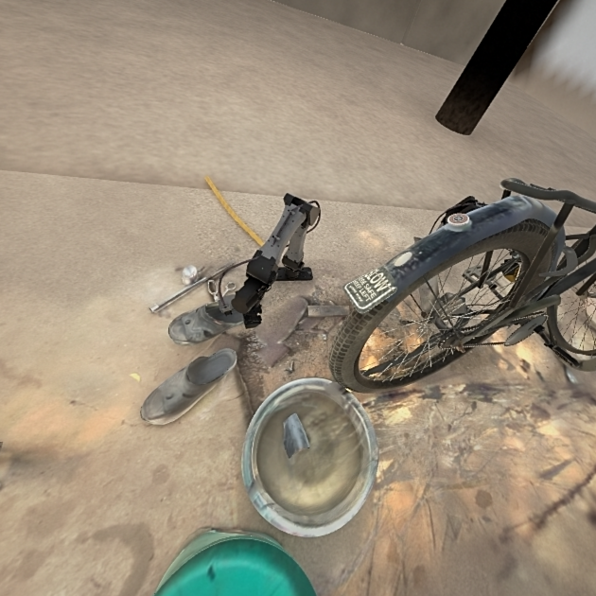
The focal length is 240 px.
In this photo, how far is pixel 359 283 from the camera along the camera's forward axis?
1.609ft

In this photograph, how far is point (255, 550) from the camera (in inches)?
17.38

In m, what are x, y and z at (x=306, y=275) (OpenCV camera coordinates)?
(0.049, -0.106, 1.133)

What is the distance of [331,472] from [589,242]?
0.994 m

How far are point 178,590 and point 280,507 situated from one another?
288mm

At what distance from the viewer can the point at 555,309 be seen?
1283 mm

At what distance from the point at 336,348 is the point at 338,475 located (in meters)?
0.428

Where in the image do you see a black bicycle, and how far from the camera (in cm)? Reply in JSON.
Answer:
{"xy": [541, 250], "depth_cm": 46.8}

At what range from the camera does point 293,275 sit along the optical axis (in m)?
1.095

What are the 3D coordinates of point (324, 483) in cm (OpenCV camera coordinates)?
(8.3, 54.2, 71.3)

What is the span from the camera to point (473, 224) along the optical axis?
0.418 m

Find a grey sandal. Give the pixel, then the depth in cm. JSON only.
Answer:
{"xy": [195, 374], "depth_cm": 80.6}

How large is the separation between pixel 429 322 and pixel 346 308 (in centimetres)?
40.2

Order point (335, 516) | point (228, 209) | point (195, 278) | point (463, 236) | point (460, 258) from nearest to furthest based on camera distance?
point (463, 236) < point (460, 258) < point (335, 516) < point (195, 278) < point (228, 209)

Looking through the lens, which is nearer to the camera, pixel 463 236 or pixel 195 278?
pixel 463 236

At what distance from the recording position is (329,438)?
0.780m

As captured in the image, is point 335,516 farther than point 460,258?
Yes

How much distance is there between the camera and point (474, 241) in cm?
42.4

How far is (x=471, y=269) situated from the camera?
889mm
